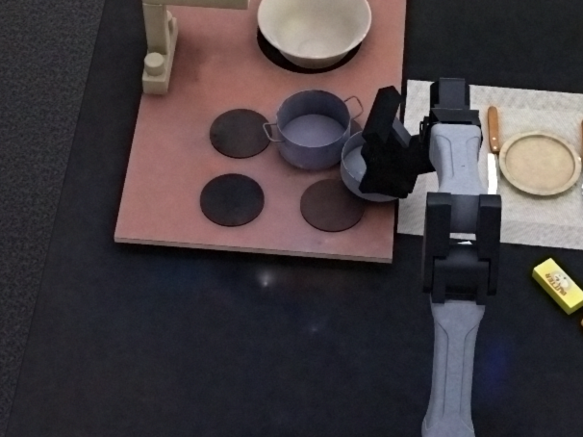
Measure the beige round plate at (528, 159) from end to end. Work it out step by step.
Actual span ~ 12.9 cm
Opposite edges: (499, 162), (580, 162)
Span in pixels = 580 - 499 = 81 px
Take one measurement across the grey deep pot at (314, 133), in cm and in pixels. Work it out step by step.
Actual span ~ 12.8 cm
Opposite edges: (291, 164), (325, 90)
Span in pixels = sqrt((325 - 291)**2 + (164 - 90)**2) = 81 px
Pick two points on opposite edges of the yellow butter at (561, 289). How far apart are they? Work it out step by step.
Actual span ~ 8.8 cm
Opposite edges: (538, 264), (579, 307)
Span in pixels = sqrt((579 - 538)**2 + (307 - 264)**2) = 59 px
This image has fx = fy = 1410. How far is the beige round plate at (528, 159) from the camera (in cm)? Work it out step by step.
Depth = focal length * actual span / span in pixels = 1410 * 12.9 / 81 = 224.6 cm
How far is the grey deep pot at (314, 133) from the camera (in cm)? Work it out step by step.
Depth = focal length * actual span / span in pixels = 1410 * 12.8 / 81 = 222.8 cm
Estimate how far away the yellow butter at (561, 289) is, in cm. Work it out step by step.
Depth = focal length * actual span / span in pixels = 1410 * 8.8 / 59 = 210.3 cm
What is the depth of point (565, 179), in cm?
220.9
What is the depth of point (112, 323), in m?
2.052
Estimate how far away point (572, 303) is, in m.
2.062
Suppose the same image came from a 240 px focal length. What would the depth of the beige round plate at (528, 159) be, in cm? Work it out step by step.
Depth = focal length * actual span / span in pixels = 240 * 12.9 / 81 = 38.2 cm
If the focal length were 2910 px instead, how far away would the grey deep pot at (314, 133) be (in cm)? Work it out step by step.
Depth = focal length * actual span / span in pixels = 2910 * 12.8 / 81 = 459.9 cm
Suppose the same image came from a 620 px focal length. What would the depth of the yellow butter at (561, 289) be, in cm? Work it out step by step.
Depth = focal length * actual span / span in pixels = 620 * 8.8 / 59 = 92.5 cm
